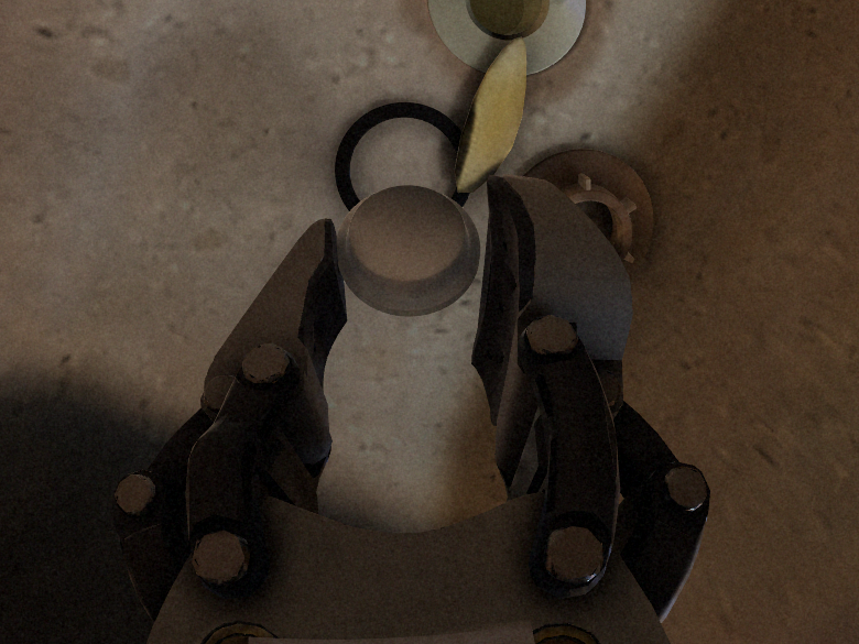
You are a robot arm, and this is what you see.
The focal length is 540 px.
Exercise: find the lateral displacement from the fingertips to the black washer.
left 21 mm
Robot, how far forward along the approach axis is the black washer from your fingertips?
52 mm
